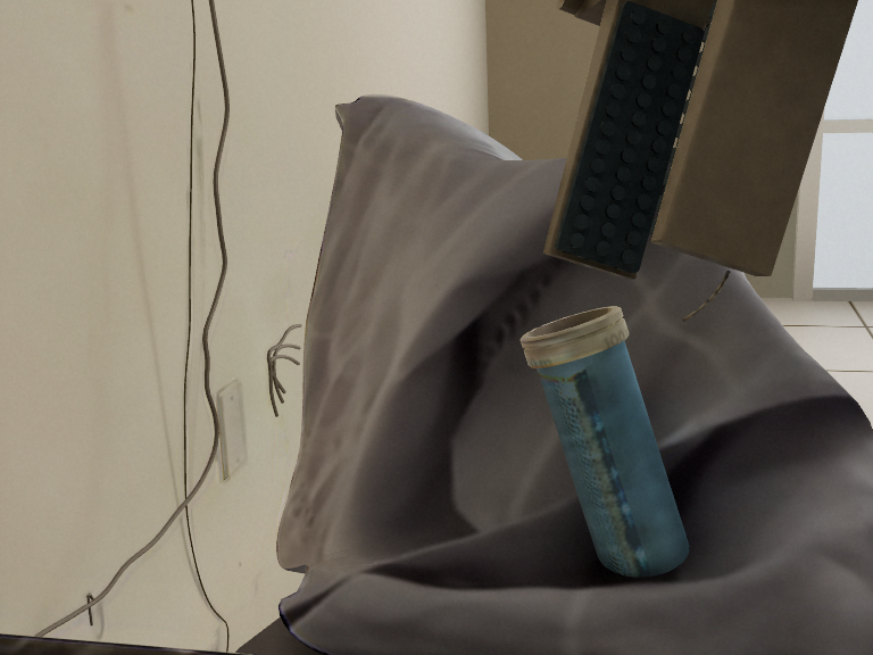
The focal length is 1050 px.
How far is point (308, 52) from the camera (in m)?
1.690
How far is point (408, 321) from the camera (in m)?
0.330
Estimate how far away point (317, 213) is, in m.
1.751
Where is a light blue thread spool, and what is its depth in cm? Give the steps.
Position in the image: (605, 373)
Edge pixels: (568, 316), (650, 576)
Size in the image = √((650 − 568)² + (576 − 316)²) = 273 px
Real size ≈ 5.2 cm
Distance from the camera = focal length × real size / size in the image = 1050 × 5.2 / 273 = 20.0 cm
